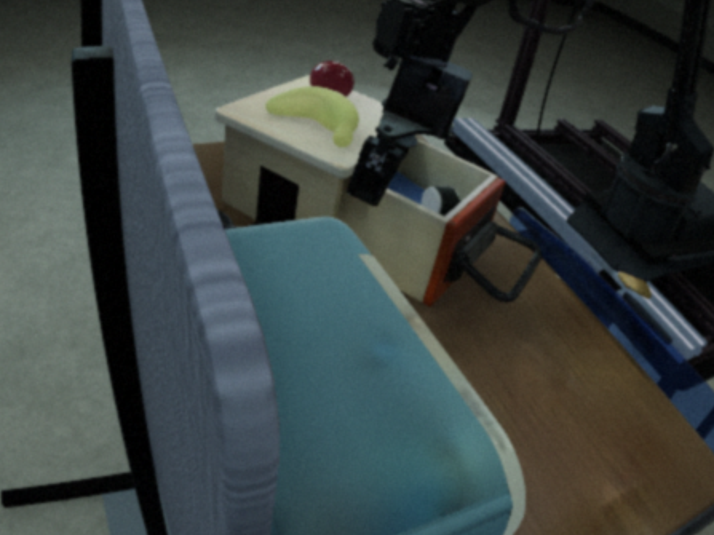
Looking through the camera, point (103, 353) is about 1.238 meters away.
From the camera's viewpoint, the closer of point (130, 443) and the banana at (320, 103) is point (130, 443).
The camera is separated from point (221, 393) by 0.074 meters.
